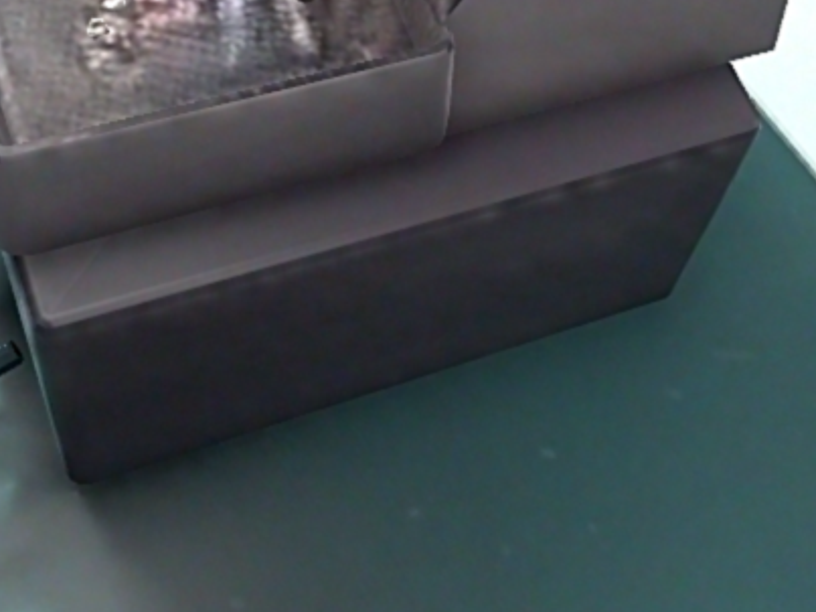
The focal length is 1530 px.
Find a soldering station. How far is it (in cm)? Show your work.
Location: (418, 274)
Edge pixels: (36, 370), (728, 189)
Size in the image = sqrt((728 - 36)**2 + (370 - 189)**2) = 715 px
Real size ~ 13.5 cm
Depth = focal length * real size / size in the image = 1530 * 13.5 / 715 = 28.9 cm
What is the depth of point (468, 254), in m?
0.285
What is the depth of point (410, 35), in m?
0.262
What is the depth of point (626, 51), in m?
0.283
